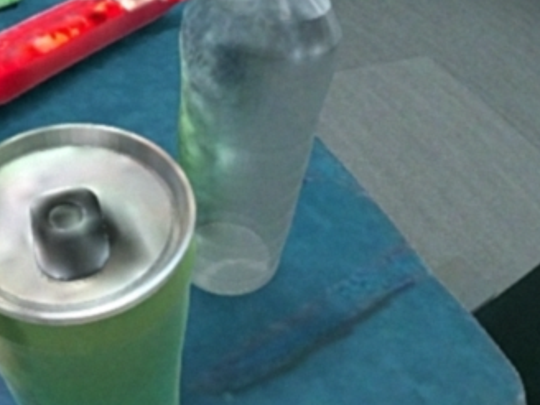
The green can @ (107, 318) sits 0.09 m from the camera.
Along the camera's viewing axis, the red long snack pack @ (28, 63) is 0.32 m out.
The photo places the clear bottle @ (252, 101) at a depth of 0.17 m.
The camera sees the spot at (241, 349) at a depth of 0.24 m.
